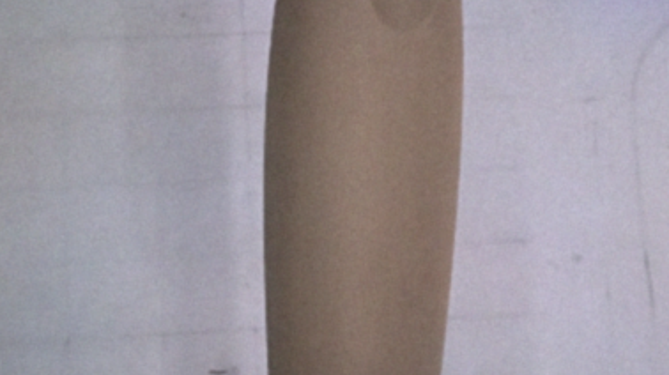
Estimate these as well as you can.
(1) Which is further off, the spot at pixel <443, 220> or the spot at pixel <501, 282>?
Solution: the spot at pixel <501, 282>
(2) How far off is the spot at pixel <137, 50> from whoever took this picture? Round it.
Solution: 26 cm
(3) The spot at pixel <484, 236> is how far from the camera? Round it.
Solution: 25 cm
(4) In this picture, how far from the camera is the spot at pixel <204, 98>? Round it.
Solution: 25 cm
